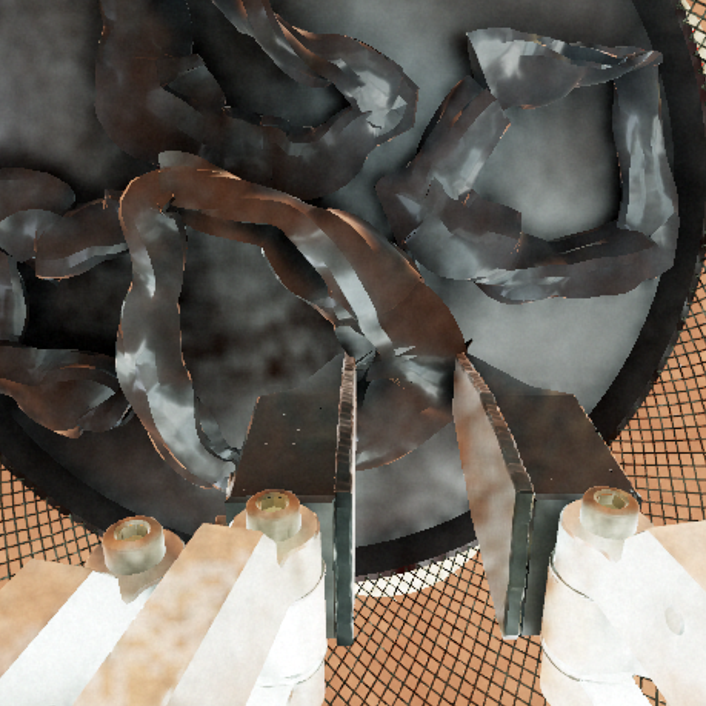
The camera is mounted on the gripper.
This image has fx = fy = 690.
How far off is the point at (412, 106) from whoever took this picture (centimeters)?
14.0 cm
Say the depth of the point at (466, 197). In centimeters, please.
14.7 cm
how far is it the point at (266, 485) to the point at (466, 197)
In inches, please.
3.6 in
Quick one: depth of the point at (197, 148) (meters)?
0.136 m
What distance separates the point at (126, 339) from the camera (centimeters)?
12.5 cm
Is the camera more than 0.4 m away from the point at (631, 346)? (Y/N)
N
